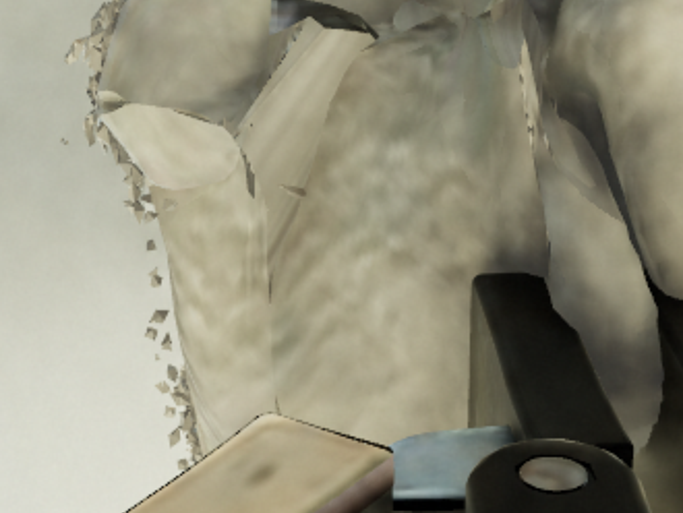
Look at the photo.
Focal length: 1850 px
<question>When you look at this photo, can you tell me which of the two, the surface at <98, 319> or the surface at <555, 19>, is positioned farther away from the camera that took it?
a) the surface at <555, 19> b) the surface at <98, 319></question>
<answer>b)</answer>
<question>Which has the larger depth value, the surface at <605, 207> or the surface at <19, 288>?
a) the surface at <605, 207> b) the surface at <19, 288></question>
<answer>b)</answer>
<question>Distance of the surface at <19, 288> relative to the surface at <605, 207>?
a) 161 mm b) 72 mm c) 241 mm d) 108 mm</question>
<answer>a)</answer>
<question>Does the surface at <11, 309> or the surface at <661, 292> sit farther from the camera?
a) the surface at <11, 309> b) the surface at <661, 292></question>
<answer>a)</answer>
